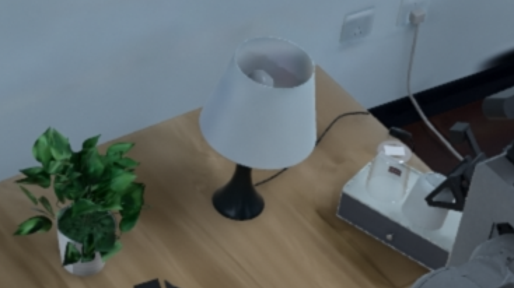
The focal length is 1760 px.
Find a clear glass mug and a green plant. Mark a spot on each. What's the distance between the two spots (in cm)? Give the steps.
Clear glass mug: at (398, 162), depth ≈ 318.9 cm
Green plant: at (109, 185), depth ≈ 301.8 cm
Gap in the image plane ≈ 52.4 cm
Depth gap = 318.9 - 301.8 = 17.1 cm
Straight-line distance = √(gap in the image plane² + depth gap²) = √(52.4² + 17.1²) = 55.1 cm
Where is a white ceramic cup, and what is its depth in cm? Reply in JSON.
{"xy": [426, 216], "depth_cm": 309.8}
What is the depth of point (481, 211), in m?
2.423
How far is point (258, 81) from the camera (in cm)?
310.8
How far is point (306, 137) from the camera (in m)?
3.121
